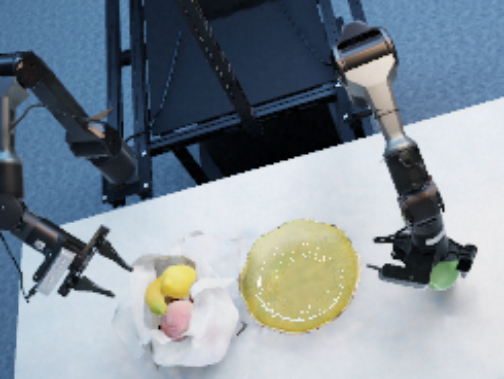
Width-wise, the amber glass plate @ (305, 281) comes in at 0.8ft.
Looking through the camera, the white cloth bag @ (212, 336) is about 4.0ft away.
